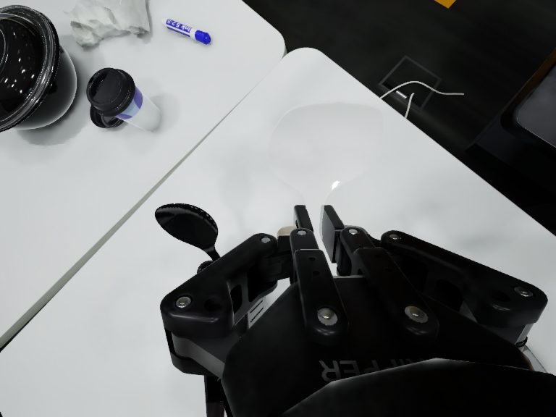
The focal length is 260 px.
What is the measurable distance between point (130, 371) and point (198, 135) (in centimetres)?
44.2

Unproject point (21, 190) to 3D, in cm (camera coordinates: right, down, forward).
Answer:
(-55.7, -4.0, 56.0)

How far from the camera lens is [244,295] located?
0.11m

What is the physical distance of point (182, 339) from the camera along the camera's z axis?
0.270ft

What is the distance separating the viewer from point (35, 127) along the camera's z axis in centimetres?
52.4

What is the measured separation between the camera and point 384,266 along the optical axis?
9.3 cm

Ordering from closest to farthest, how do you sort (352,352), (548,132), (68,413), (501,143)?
(352,352) → (548,132) → (68,413) → (501,143)

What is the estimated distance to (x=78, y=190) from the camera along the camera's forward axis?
52.8cm

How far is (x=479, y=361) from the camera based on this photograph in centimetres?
6.7

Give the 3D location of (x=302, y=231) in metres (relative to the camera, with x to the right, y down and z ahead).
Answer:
(0.012, 0.011, 0.128)

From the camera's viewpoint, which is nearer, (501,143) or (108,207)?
(108,207)

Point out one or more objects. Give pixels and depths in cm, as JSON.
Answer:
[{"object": "blue marker", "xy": [170, 25], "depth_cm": 51.6}, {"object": "black bowl", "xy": [58, 90], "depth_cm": 49.6}, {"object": "black spoon", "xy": [174, 220], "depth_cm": 27.5}, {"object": "clear spoon", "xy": [304, 158], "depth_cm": 14.9}, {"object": "paper coffee cup", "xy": [138, 107], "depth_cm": 44.4}]

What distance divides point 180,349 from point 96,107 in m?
0.47

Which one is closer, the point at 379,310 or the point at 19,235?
the point at 379,310

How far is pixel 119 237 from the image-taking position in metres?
0.49

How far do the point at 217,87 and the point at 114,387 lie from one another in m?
0.58

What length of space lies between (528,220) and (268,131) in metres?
0.41

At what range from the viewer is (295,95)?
455mm
